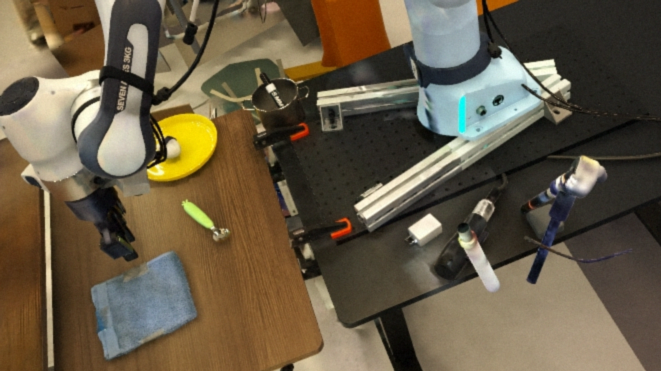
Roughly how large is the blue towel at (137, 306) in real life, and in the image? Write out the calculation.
Physical span ~ 17.0 cm
Opposite edges: (97, 326), (187, 283)
Span in the image = sqrt((187 - 97)**2 + (326 - 283)**2) = 100 px
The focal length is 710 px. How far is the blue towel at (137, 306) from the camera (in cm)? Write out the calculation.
Depth = focal length * physical span / span in the image = 710 * 17.0 / 100 = 120.7 cm
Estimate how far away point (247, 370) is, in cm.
114.2
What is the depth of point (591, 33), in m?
1.449
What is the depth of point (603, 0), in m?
1.507
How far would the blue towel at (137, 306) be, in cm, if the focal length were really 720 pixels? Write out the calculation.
Depth = focal length * physical span / span in the image = 720 * 17.0 / 100 = 122.4 cm
